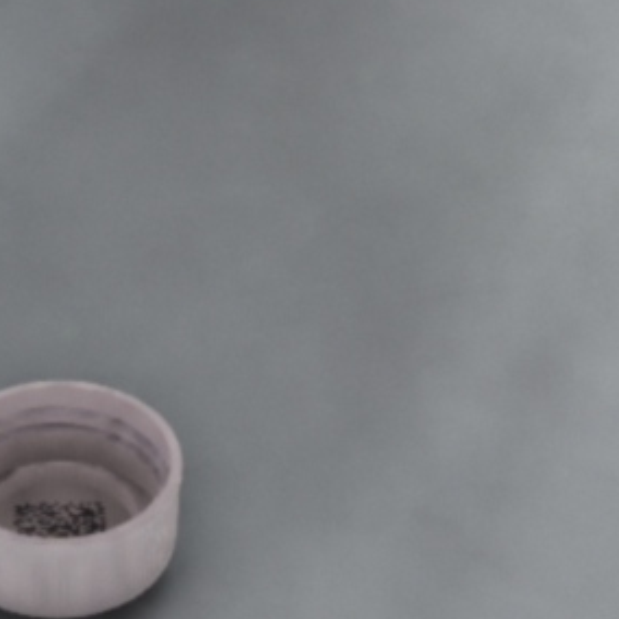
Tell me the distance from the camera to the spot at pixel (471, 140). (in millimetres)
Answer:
Roughly 388 mm.
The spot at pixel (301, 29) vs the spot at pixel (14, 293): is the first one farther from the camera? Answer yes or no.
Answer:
Yes.
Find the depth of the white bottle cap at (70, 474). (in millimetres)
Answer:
Roughly 318 mm.
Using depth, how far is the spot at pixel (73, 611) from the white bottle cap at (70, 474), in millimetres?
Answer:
Roughly 24 mm.
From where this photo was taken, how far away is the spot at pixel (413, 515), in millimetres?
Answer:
Roughly 321 mm.
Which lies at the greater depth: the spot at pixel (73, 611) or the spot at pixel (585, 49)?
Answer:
The spot at pixel (585, 49).
